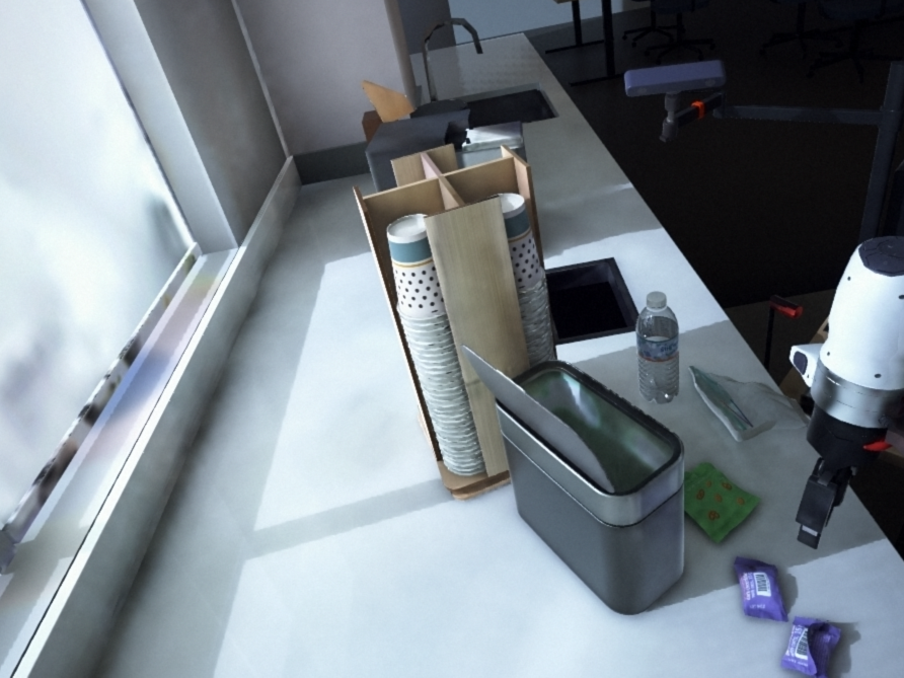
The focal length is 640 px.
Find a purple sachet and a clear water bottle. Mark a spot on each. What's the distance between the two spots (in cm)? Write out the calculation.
Purple sachet: pixel (808, 658), depth ≈ 68.2 cm
Clear water bottle: pixel (659, 356), depth ≈ 99.9 cm
Gap in the image plane ≈ 29.9 cm
Depth gap = 99.9 - 68.2 = 31.7 cm
Distance = √(gap in the image plane² + depth gap²) = √(29.9² + 31.7²) = 43.6 cm
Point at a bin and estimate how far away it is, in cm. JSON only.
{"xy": [584, 501], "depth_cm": 70.7}
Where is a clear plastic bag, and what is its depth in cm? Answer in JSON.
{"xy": [742, 419], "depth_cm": 96.0}
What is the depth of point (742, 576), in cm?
77.8
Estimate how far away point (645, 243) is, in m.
1.503
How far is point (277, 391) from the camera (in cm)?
126.4
